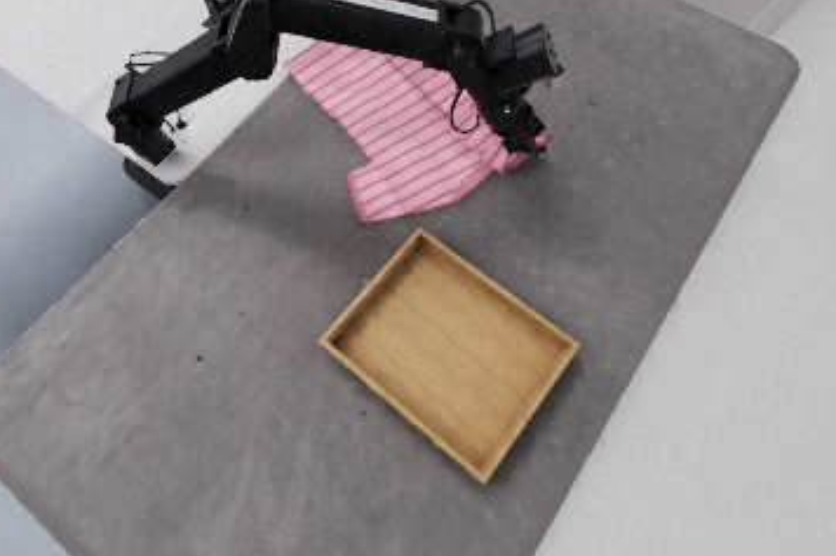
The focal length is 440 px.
- estimated width of the box at (x=414, y=355): 289 mm
- the box at (x=414, y=355) depth (from camera): 651 mm
